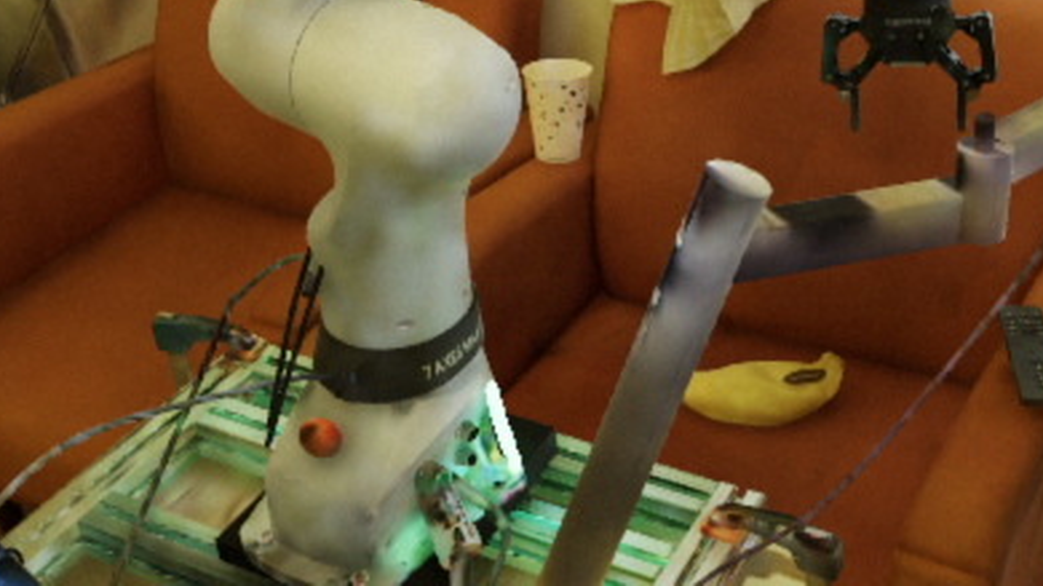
Looking at the white paper cup and the remote control, the camera sits closer to the remote control.
Taking depth into account, the white paper cup located at <562, 105> and the remote control located at <1025, 322> are 2.1 feet apart.
A ruler laid along the white paper cup would read about 0.4 feet.
By my estimate, the yellow banana plush is 5.3 feet from the camera.
The span of the white paper cup from edge to edge is 0.2 feet.
